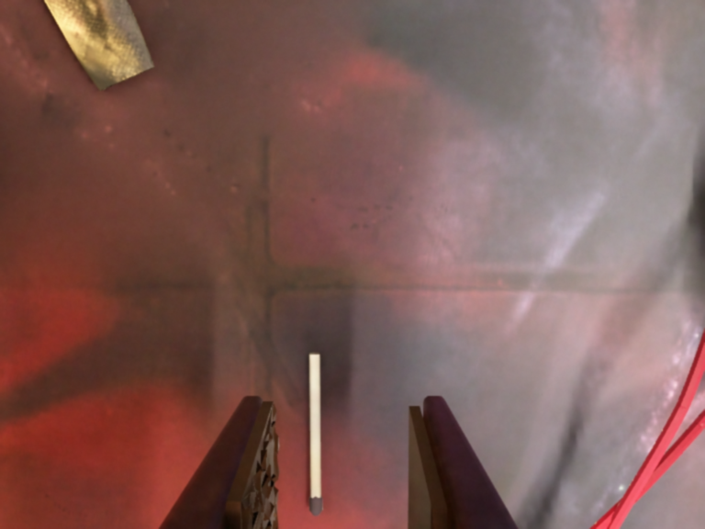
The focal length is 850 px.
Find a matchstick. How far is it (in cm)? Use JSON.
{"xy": [315, 509], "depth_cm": 20.1}
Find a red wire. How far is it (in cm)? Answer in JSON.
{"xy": [686, 400], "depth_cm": 17.4}
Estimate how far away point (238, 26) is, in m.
0.189
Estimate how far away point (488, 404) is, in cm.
20.1
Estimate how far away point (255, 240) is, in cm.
19.6
